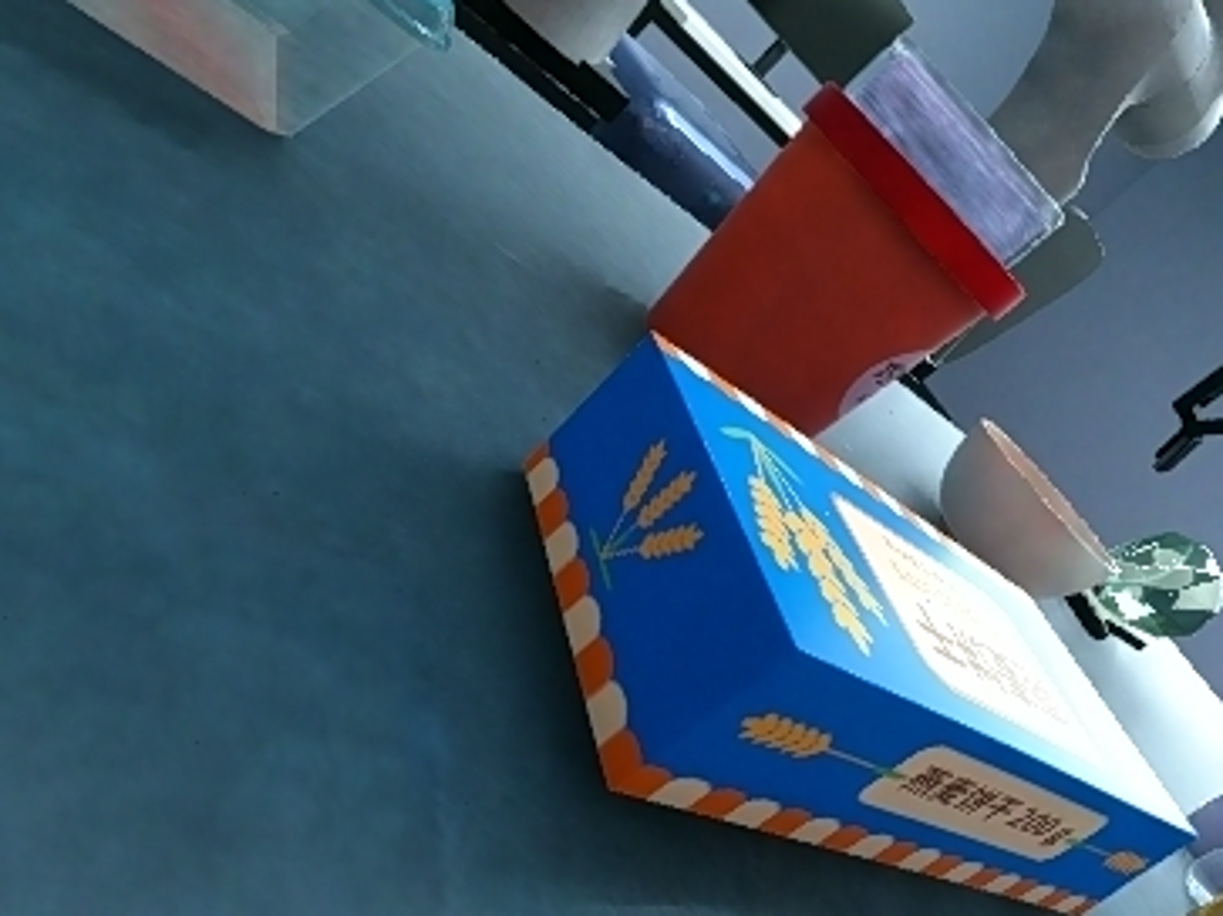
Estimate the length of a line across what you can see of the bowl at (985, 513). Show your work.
Physical size: about 10.2 cm
Opposite edges: (950, 456), (1073, 592)
Size in pixels = sqrt((1073 - 950)^2 + (592 - 456)^2) = 183 px
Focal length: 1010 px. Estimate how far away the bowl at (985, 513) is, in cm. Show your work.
Depth = focal length * physical size / size in pixels = 1010 * 10.2 / 183 = 56.3 cm
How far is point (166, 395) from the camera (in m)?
0.173
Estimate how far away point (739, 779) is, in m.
0.198
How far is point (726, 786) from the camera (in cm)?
19.9
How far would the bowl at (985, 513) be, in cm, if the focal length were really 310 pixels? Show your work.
Depth = focal length * physical size / size in pixels = 310 * 10.2 / 183 = 17.3 cm
